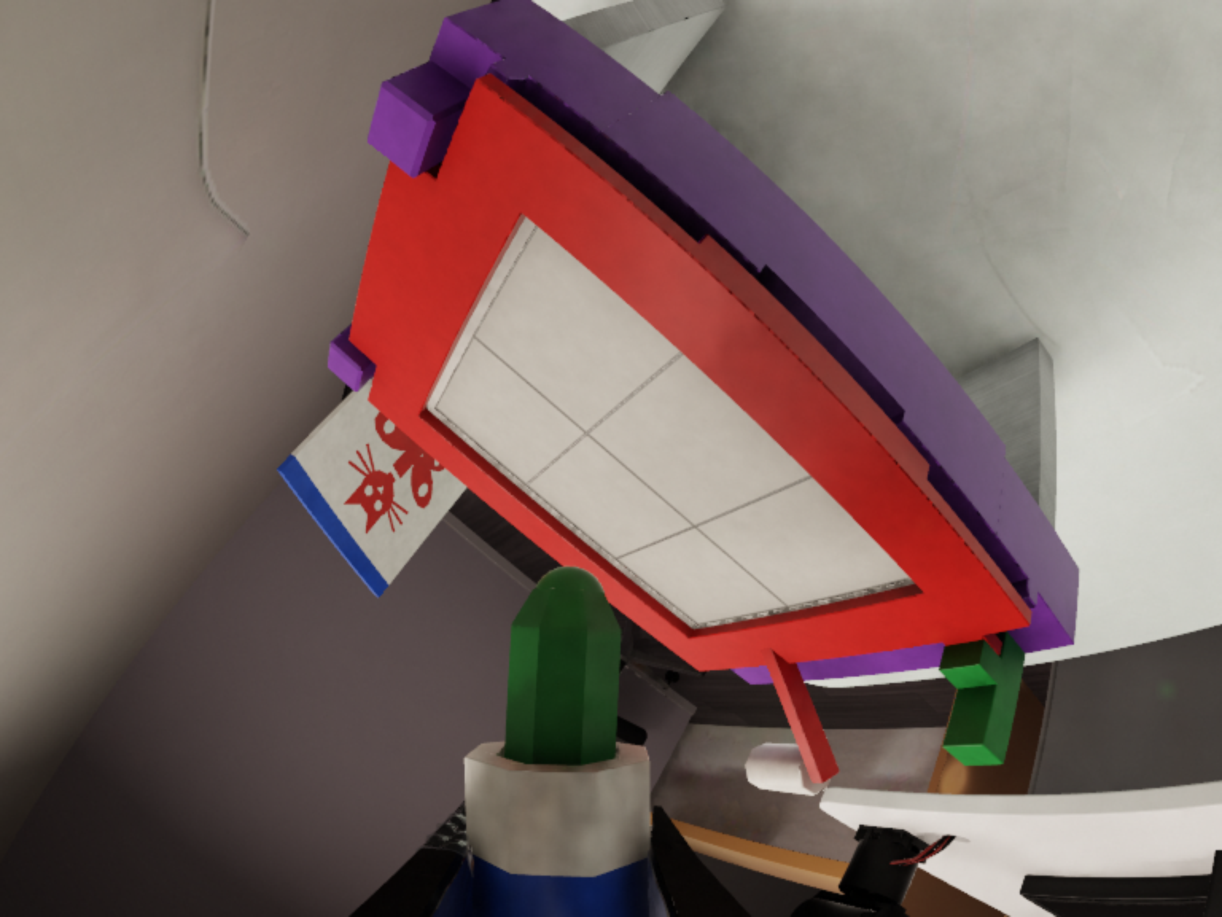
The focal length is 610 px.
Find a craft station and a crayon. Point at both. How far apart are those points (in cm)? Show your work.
Craft station: at (996, 593), depth ~ 10.7 cm
Crayon: at (560, 636), depth ~ 8.6 cm
Difference in the image plane ~ 8.8 cm
Depth difference = 10.7 - 8.6 = 2.1 cm
Distance = sqrt(difference in the image plane**2 + depth difference**2) = sqrt(8.8**2 + 2.1**2) = 9.0 cm
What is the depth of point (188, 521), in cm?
140.8
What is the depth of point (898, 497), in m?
0.105
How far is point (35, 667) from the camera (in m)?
0.880
